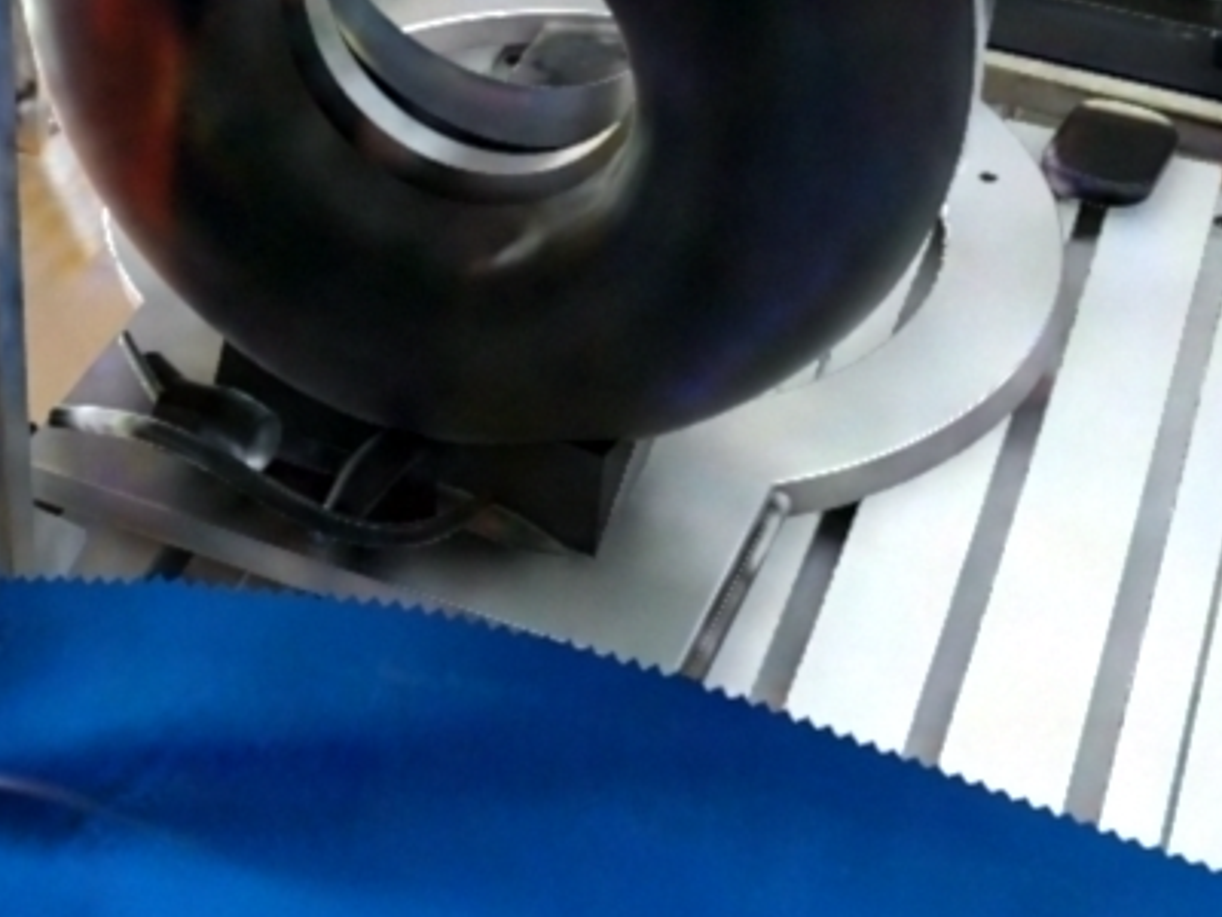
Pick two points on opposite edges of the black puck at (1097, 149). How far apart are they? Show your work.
Actual size: about 3.7 cm
Opposite edges: (1051, 134), (1163, 172)
Apparent size = sqrt((1163 - 1051)^2 + (172 - 134)^2) = 118 px
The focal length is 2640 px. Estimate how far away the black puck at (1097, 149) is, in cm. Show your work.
Depth = focal length * actual size / apparent size = 2640 * 3.7 / 118 = 82.8 cm
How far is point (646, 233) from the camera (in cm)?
62.8
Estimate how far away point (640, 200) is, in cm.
62.8
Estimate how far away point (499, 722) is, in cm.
62.8
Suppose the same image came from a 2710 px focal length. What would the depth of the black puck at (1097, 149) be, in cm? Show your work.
Depth = focal length * actual size / apparent size = 2710 * 3.7 / 118 = 85.0 cm
